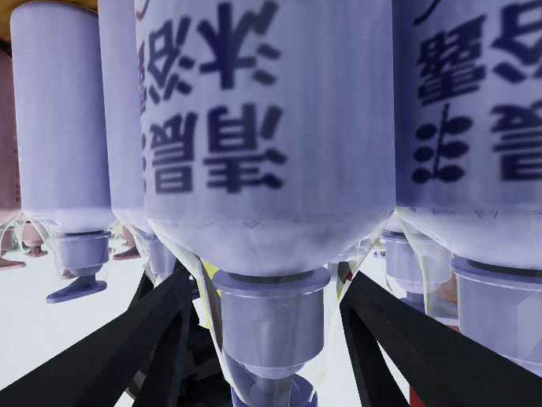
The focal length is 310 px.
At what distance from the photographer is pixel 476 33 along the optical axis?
8.0 cm

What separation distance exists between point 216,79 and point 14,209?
312 millimetres

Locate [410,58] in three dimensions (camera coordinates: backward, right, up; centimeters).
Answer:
(-9.6, 4.2, 4.4)

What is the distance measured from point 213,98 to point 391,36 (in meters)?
0.06

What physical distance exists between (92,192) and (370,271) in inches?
26.75

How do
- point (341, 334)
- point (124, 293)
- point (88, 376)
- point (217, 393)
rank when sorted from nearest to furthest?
point (88, 376) < point (217, 393) < point (341, 334) < point (124, 293)

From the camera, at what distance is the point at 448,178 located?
3.41 inches

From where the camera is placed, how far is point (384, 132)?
3.22 inches

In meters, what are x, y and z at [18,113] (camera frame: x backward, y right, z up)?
(-0.219, -0.182, 0.065)

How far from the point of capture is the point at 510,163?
0.250 feet

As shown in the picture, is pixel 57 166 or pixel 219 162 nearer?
pixel 219 162

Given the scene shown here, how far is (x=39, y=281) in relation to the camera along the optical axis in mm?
1315

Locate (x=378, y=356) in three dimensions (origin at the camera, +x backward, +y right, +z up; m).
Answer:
(-0.095, 0.032, -0.046)

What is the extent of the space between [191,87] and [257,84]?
16mm

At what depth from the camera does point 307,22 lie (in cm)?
6.9

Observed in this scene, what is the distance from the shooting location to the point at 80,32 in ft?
0.72

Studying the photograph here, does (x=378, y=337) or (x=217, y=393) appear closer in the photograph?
(x=378, y=337)

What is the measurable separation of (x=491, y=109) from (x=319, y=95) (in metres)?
0.04

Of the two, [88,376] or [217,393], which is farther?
[217,393]

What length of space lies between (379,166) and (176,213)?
5.2 centimetres

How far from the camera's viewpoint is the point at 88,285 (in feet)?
0.82

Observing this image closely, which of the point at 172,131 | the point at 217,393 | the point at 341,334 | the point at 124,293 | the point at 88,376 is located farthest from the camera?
the point at 124,293

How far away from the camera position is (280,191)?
0.225 feet
